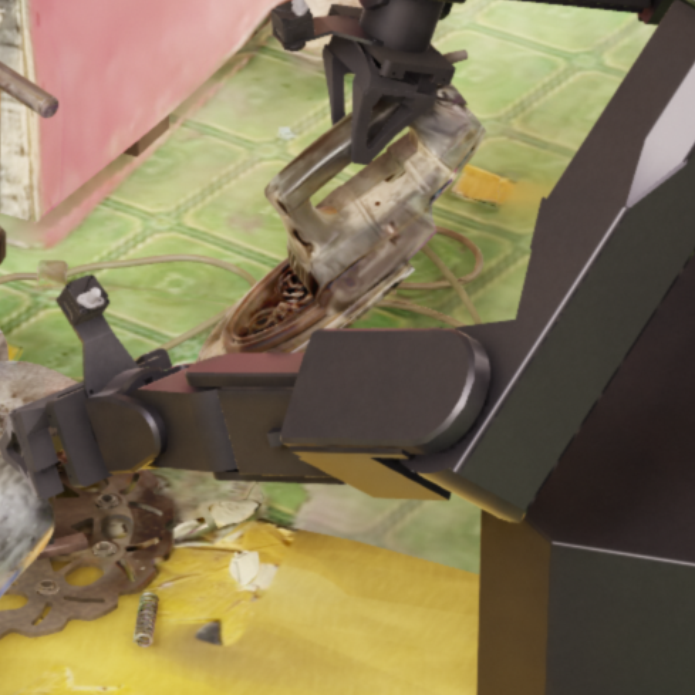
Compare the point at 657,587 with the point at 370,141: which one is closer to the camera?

point at 657,587

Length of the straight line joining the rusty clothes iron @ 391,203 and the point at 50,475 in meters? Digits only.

0.42

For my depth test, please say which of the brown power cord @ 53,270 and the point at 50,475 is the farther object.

brown power cord @ 53,270

